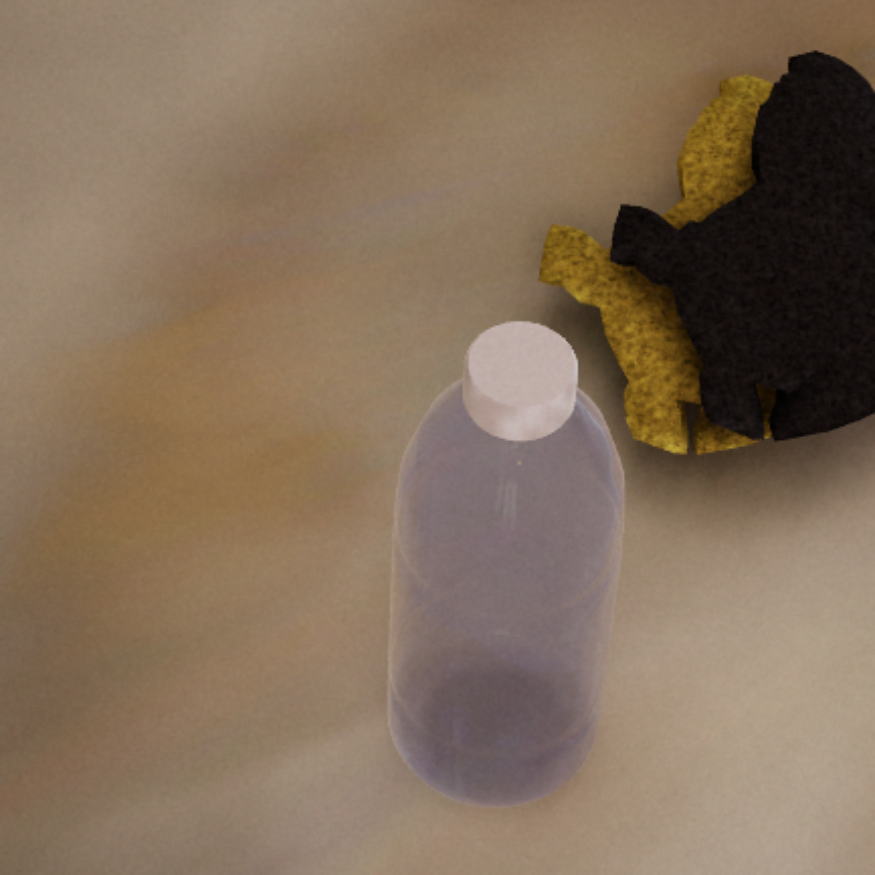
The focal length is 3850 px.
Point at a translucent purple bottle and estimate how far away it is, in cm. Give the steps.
Position in the image: (530, 669)
Edge pixels: (390, 587), (615, 603)
Span in the image = sqrt((615 - 390)^2 + (603 - 587)^2) = 226 px
Real span ≈ 6.3 cm
Distance from the camera = focal length * real span / span in the image = 3850 * 6.3 / 226 = 107.3 cm
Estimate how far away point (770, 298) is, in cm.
121.5
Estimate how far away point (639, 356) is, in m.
1.213
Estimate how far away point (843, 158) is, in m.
1.241
